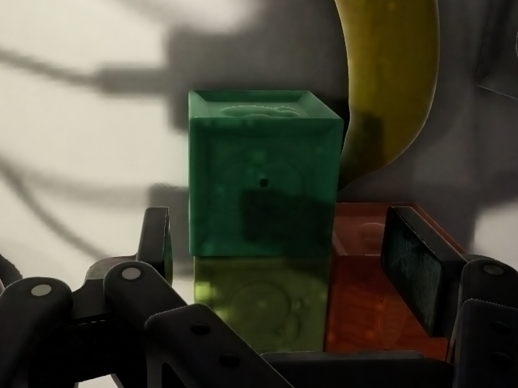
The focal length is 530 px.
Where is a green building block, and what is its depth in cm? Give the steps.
Pixel: (288, 142)
Endpoints: (188, 172), (339, 172)
Span in pixels = 339 - 188 = 151 px
Actual span ≈ 5.4 cm
Distance = focal length * actual span / span in pixels = 530 * 5.4 / 151 = 19.0 cm
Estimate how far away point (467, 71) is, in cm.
23.2
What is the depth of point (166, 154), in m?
0.242
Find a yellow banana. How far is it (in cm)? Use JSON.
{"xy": [380, 100], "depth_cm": 20.3}
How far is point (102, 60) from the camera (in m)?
0.227
